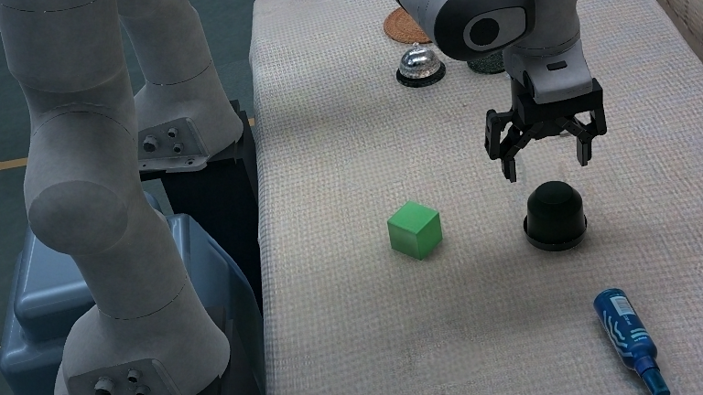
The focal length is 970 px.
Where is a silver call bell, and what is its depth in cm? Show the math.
Pixel: (415, 69)
Edges: (400, 59), (441, 79)
Span in pixels = √((441 − 400)² + (79 − 59)²) = 46 px
Actual span ≈ 7.7 cm
Distance from the camera = focal length × actual span ÷ span in pixels = 970 × 7.7 ÷ 46 = 162.4 cm
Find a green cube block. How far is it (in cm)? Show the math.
Pixel: (420, 238)
Edges: (388, 219), (441, 240)
Span in pixels = √((441 − 388)² + (240 − 219)²) = 57 px
Actual span ≈ 8.0 cm
Distance from the camera = focal length × actual span ÷ span in pixels = 970 × 8.0 ÷ 57 = 136.1 cm
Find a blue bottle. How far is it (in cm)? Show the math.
Pixel: (631, 350)
Edges: (612, 342), (643, 324)
Span in pixels = √((643 − 612)² + (342 − 324)²) = 36 px
Actual span ≈ 4.0 cm
Distance from the camera = focal length × actual span ÷ span in pixels = 970 × 4.0 ÷ 36 = 107.8 cm
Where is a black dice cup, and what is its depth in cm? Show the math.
Pixel: (551, 207)
Edges: (556, 181), (556, 244)
Span in pixels = 244 − 181 = 63 px
Actual span ≈ 8.2 cm
Distance from the camera = focal length × actual span ÷ span in pixels = 970 × 8.2 ÷ 63 = 126.3 cm
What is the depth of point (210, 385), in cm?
118.2
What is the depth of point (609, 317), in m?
1.12
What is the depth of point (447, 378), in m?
1.14
